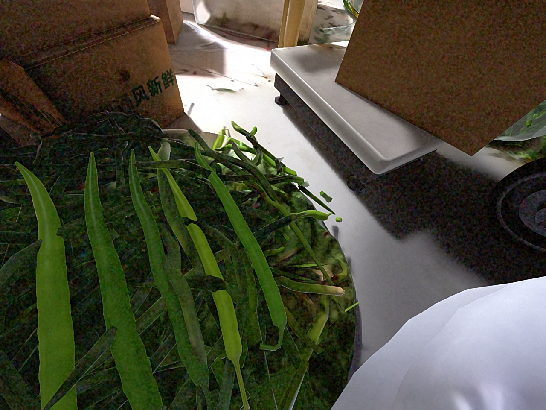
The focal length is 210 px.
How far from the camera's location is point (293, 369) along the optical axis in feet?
0.747

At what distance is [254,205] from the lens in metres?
0.328

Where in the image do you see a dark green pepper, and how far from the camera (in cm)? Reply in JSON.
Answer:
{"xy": [146, 387], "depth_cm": 11.8}

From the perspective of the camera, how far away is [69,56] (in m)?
0.277

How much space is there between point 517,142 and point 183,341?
926 mm

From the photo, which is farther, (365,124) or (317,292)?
(365,124)

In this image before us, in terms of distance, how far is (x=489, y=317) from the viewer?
0.155 m

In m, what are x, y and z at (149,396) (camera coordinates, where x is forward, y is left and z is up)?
(0.117, 0.069, -0.107)

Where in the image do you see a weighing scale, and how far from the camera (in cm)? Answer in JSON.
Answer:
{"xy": [393, 137], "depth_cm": 36.5}

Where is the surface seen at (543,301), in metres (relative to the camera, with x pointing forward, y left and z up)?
(0.164, -0.213, -0.076)

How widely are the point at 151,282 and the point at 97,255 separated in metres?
0.041

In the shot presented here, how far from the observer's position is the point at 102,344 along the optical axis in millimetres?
120

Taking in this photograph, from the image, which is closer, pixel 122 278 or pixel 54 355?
pixel 54 355

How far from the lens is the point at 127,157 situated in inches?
11.04

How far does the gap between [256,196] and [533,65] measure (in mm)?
399

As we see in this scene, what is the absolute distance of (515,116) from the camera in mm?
302

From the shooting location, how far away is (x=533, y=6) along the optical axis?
24.1 centimetres

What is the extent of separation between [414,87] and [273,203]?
0.338 m

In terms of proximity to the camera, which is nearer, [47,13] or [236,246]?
[236,246]
